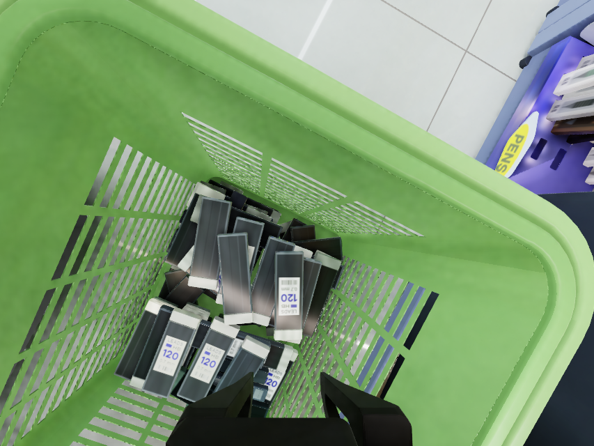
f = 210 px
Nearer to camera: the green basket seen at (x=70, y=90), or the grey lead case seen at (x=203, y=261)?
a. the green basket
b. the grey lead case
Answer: a. the green basket
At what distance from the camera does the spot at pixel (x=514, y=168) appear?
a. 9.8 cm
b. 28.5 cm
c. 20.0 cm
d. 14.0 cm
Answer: b. 28.5 cm
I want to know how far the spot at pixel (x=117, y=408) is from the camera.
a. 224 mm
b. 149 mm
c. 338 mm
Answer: a. 224 mm
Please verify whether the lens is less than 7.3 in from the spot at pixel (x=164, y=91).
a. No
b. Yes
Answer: b. Yes
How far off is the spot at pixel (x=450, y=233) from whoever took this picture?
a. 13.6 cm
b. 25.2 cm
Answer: a. 13.6 cm
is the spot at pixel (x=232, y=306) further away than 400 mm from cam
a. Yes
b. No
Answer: b. No
